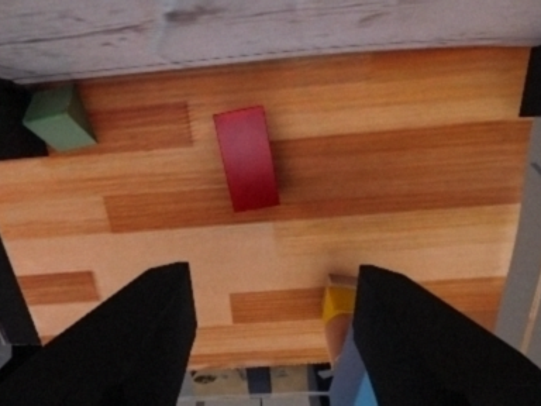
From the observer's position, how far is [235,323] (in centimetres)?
22.2

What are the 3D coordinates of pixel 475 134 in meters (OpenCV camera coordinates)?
(0.140, -0.047, 0.181)

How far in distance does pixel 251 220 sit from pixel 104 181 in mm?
111

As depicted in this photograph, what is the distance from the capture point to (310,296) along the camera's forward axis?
215 mm

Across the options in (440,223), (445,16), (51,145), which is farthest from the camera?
(440,223)

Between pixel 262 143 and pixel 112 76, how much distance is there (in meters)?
0.112

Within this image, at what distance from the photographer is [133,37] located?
0.358ft

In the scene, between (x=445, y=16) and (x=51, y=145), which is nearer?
(x=445, y=16)

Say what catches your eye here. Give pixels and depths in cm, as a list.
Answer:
- green triangular block (58, 107): 15.7 cm
- red arch (261, 191): 15.9 cm

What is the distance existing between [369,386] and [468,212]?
0.153 m

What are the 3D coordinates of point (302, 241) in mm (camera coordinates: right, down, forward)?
(24, 30, 202)

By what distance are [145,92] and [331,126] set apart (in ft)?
0.416

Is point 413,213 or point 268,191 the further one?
point 413,213

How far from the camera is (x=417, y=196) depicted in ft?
0.632

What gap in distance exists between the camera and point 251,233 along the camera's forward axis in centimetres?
19.9

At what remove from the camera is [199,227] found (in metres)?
0.198

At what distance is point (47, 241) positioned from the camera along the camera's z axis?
199 mm

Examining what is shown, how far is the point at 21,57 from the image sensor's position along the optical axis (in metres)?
0.119
